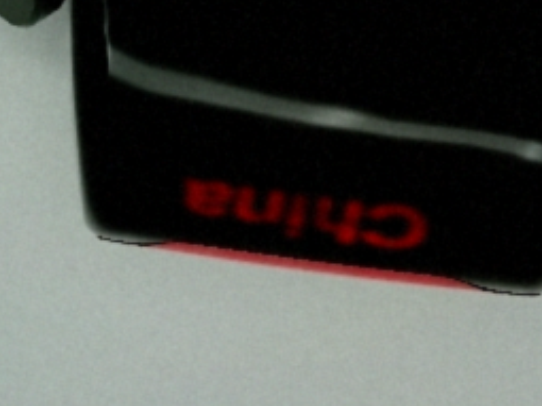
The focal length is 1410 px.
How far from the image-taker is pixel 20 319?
18.7 cm

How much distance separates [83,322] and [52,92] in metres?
0.04

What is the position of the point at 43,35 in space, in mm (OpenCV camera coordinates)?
(-25, -18, 154)

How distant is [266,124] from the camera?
4.70 inches

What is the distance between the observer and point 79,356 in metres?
0.19

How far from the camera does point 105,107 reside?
0.12 m

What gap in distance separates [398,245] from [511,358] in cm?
7.0

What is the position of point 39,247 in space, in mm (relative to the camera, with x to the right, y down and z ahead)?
(-29, 6, 177)

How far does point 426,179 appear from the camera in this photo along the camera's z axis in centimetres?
12.1

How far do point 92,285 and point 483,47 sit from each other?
8.3cm

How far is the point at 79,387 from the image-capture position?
0.645ft

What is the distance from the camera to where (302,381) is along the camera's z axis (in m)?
0.20

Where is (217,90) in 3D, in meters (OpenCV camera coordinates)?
(-0.004, -0.009, 0.118)

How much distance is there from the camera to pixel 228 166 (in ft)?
0.40

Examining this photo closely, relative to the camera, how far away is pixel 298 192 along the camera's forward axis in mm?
123
